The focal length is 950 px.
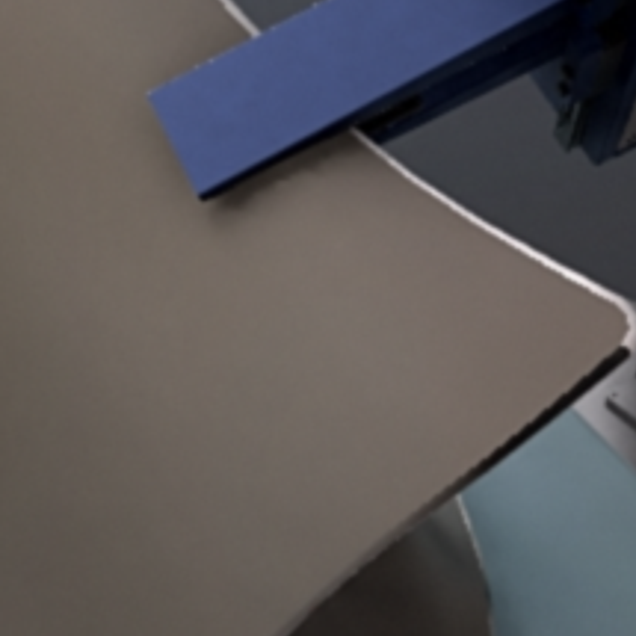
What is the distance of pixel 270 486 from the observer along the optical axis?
17.8 cm

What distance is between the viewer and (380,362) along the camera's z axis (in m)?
0.17

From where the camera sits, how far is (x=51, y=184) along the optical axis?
0.702 feet

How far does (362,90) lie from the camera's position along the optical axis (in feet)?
0.61

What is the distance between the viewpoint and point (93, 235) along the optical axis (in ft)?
0.68

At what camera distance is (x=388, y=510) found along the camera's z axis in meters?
0.17

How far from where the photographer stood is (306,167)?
190mm

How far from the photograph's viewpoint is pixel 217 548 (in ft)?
0.59

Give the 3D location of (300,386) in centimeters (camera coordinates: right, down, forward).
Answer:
(-0.3, 1.2, 17.8)

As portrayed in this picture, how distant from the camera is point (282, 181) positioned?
0.19 meters

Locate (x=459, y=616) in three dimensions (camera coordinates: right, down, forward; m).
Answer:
(0.044, 0.089, 0.305)

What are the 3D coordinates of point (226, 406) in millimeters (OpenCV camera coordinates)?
(-17, 16, 186)
